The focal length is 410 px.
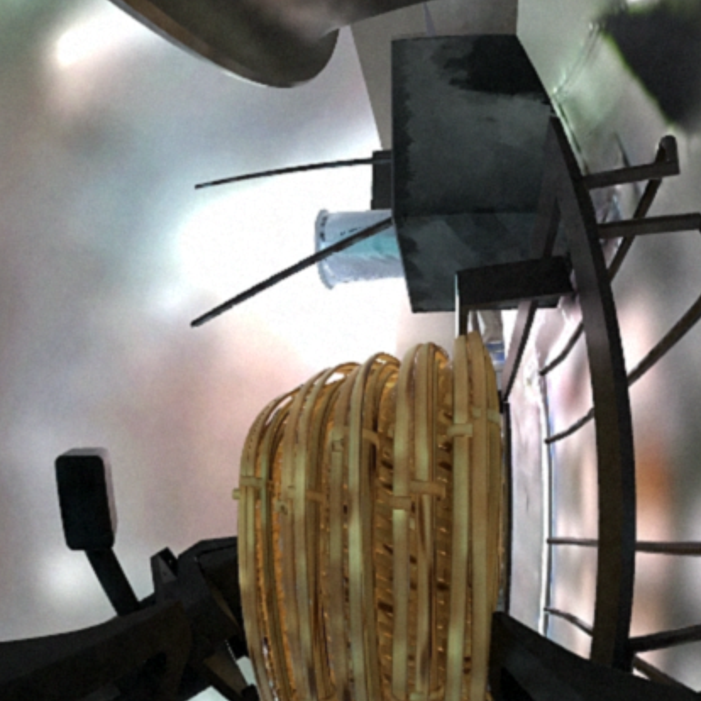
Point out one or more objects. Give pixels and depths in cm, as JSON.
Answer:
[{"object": "thin black stick", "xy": [215, 312], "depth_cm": 32.8}, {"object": "black wire rack", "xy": [518, 285], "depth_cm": 10.4}, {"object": "tan wicker basket", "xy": [293, 518], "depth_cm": 9.1}]

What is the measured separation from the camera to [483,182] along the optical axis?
6.63 inches

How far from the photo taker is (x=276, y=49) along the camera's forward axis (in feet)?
0.28

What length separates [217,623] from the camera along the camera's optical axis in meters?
0.13

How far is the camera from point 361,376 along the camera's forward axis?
4.13 inches

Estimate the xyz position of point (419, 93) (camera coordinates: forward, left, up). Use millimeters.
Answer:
(203, -38, 149)

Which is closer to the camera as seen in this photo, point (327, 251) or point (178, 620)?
point (178, 620)

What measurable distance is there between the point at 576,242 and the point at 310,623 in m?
0.11

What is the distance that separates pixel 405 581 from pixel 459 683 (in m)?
0.03

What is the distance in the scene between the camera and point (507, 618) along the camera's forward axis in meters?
0.07

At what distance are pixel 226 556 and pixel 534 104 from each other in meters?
0.28

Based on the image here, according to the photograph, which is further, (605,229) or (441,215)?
(441,215)

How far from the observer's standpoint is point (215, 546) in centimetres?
18.6

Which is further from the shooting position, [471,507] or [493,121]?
[493,121]

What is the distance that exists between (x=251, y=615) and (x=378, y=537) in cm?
3.9

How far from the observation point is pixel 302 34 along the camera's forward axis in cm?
9.0

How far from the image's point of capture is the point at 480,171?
0.17m

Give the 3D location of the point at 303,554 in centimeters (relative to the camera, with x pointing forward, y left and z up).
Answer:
(8.5, 1.1, -4.6)
